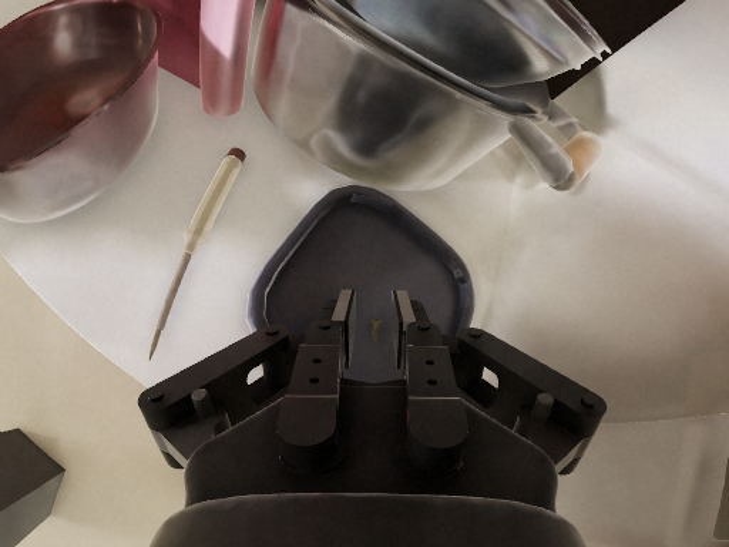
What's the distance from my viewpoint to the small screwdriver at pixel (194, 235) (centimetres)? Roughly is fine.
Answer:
15
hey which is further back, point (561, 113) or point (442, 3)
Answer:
point (561, 113)
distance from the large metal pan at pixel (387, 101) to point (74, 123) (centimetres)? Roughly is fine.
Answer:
21
